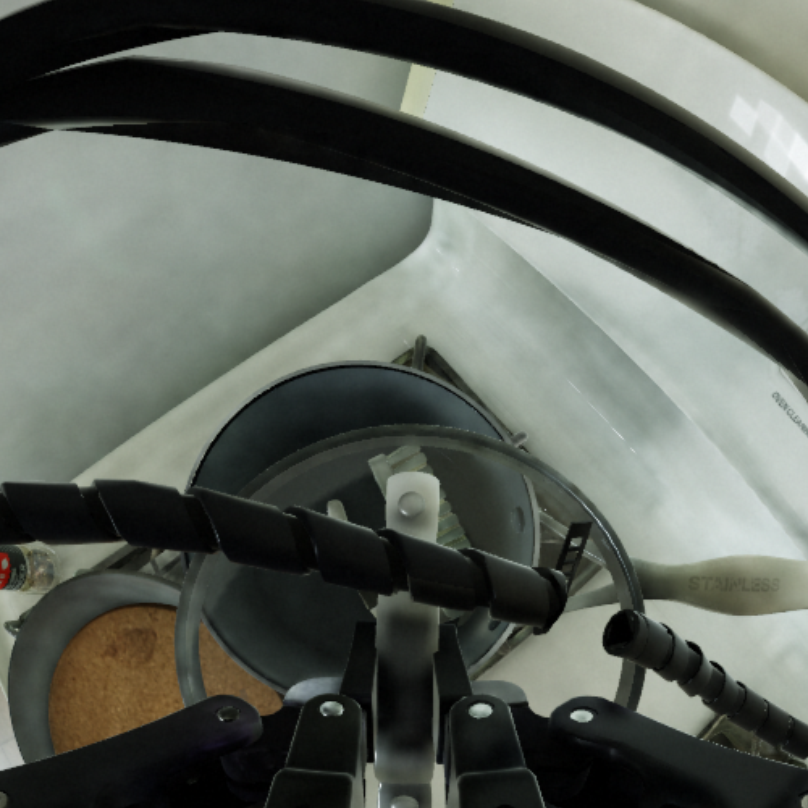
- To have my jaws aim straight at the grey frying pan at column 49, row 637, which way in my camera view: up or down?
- down
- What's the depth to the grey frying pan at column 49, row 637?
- ~19.5 cm
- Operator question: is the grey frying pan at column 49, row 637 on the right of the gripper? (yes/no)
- no
